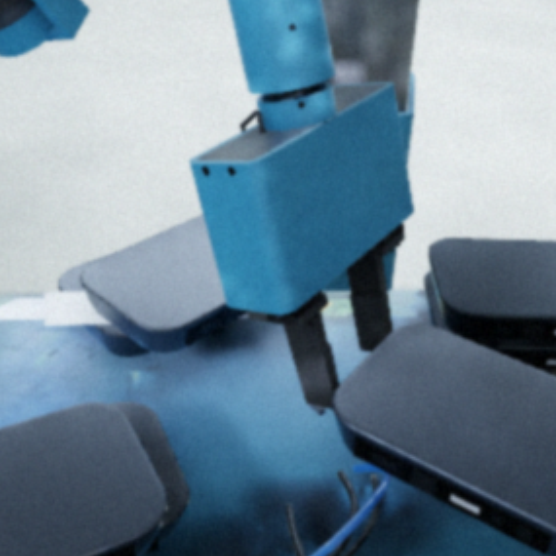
| the spot at pixel column 549, row 480 z distance from camera | 431 mm |
| distance camera to the spot at pixel column 309, row 133 | 426 mm |
| which nearer the spot at pixel column 336, row 203 or the spot at pixel column 342, row 71 | the spot at pixel column 336, row 203 |
| proximity winner the spot at pixel column 36, row 246 vs the spot at pixel column 186, row 238 | the spot at pixel column 186, row 238 |
| depth at the spot at pixel column 24, row 361 | 648 mm |
| dist the spot at pixel column 24, row 361 to the spot at pixel column 309, row 133 | 333 mm |
